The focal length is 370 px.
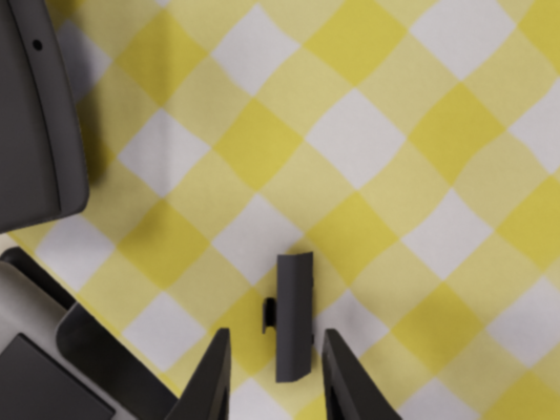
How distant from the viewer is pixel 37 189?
4.94 inches

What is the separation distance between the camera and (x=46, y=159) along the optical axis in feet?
0.416

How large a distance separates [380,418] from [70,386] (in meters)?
0.655

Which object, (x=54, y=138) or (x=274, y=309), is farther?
(x=274, y=309)

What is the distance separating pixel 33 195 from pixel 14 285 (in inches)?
23.70

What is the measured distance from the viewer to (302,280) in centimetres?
16.1

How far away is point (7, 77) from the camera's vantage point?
0.116 metres

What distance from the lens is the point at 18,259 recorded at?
65.8 cm

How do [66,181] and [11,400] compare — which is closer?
[66,181]

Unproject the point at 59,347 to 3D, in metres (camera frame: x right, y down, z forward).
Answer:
(-0.317, 0.197, 0.524)

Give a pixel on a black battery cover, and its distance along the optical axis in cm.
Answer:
[289,287], 15.8 cm

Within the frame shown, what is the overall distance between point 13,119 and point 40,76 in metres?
0.018

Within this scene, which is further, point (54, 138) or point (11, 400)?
point (11, 400)

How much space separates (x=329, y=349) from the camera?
10.3 centimetres

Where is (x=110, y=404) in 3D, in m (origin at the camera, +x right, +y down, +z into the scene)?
(-0.270, 0.312, 0.587)

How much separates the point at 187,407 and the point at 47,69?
118 millimetres

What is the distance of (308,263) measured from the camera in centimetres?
16.4

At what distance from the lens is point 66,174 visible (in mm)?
133
